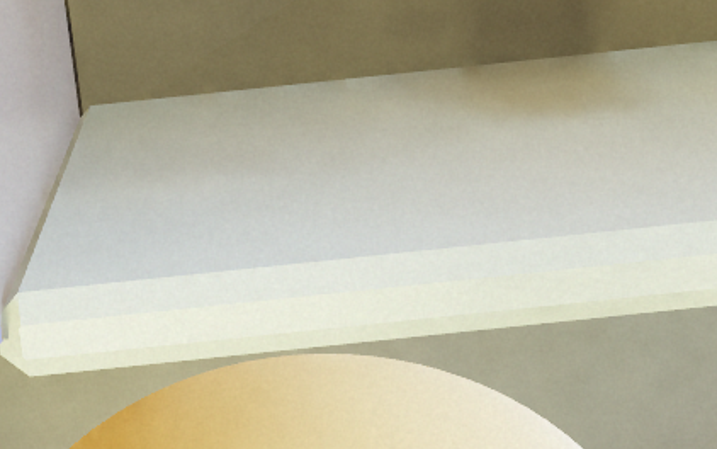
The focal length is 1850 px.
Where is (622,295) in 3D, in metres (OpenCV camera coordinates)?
(0.024, 0.006, 0.166)

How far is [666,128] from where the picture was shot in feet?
0.673

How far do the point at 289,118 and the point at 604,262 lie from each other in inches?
2.89

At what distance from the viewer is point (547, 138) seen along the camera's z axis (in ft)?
0.674

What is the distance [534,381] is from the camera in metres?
0.741

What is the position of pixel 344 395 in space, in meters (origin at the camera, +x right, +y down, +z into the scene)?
(-0.001, 0.009, 0.092)

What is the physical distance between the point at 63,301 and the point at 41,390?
57.6 cm

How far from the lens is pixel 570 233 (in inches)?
6.58

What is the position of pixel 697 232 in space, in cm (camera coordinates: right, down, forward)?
(3.0, 0.1, 16.7)

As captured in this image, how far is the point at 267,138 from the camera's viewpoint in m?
0.219

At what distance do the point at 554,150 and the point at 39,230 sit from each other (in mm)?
56

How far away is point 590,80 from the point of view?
0.235 meters

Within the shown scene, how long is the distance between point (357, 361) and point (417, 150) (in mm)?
110

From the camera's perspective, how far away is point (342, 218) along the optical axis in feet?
0.590

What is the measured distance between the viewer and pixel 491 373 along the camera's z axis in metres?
0.739

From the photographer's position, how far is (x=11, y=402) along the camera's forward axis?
2.391 feet
